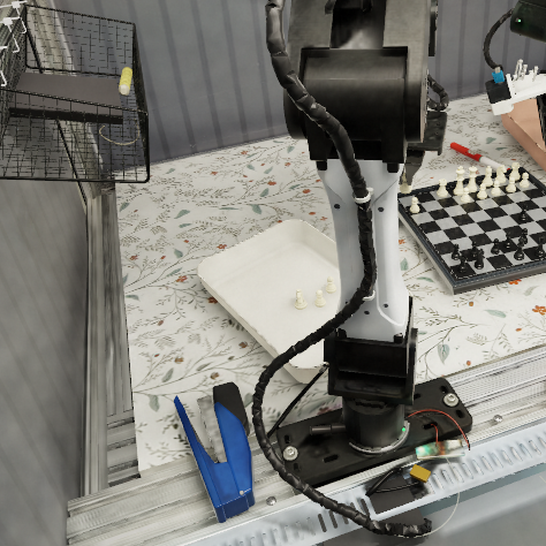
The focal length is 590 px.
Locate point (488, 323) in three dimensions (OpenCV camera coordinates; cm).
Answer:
(27.7, 6.2, 74.0)

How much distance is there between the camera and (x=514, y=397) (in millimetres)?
648

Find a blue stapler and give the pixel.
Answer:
(224, 477)

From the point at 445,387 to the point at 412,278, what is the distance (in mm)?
211

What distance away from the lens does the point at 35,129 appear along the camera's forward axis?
2.824 feet

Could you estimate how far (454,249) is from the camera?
804 millimetres

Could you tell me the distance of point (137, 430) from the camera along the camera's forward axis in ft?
2.249

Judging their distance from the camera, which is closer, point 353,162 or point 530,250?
point 353,162

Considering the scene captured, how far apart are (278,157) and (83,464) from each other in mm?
675

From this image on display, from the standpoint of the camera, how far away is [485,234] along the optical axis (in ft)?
2.782

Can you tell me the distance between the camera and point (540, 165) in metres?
1.005

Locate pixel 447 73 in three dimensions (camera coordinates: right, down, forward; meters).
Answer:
(0.399, -0.458, 1.285)

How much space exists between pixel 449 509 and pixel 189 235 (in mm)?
584

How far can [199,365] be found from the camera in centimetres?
75.0

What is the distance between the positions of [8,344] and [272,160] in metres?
0.698

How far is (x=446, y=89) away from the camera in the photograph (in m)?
1.307
